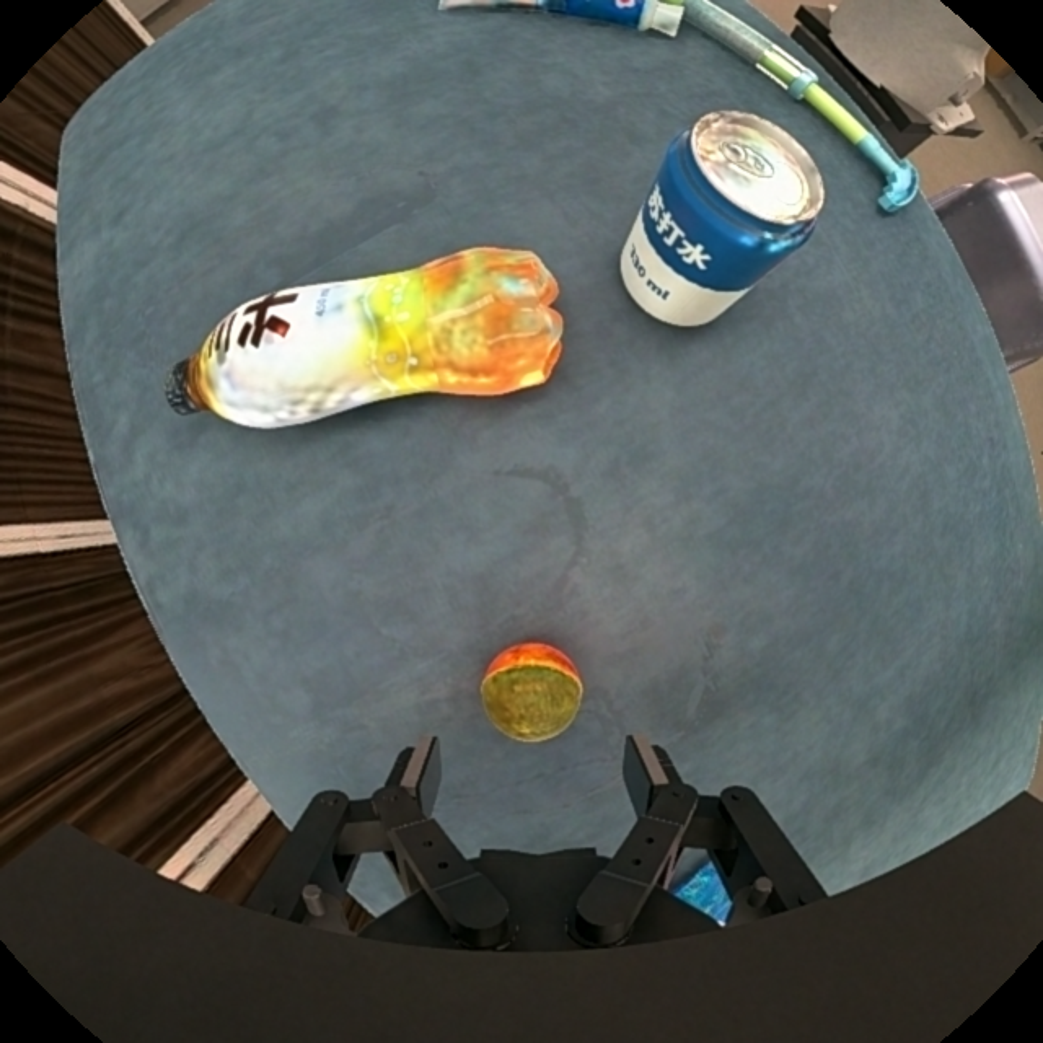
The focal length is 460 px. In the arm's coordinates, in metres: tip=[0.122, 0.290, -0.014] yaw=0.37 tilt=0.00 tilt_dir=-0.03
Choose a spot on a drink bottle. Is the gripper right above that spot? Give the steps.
Drink bottle: pixel (286, 367)
Going straight down, the gripper lands at: (531, 725)
Offset right in the image ≈ -0.102 m
Offset up in the image ≈ 0.157 m
Image right, in the arm's axes = (cos(yaw), sin(yaw)) = (cos(0.37), sin(0.37)) = (0.932, 0.362)
Image up, in the arm's axes = (-sin(yaw), cos(yaw)) = (-0.362, 0.932)
Move = offset right · image right + offset up · image up = -0.102 · (0.932, 0.362) + 0.157 · (-0.362, 0.932) = (-0.152, 0.109) m
Target = tip + move = (0.122, 0.290) + (-0.152, 0.109) = (-0.030, 0.399) m
Distance to move = √((-0.152)² + 0.109²) = 0.187 m
Lined up (within 0.02 m)? 0.187 ≥ 0.02, so no
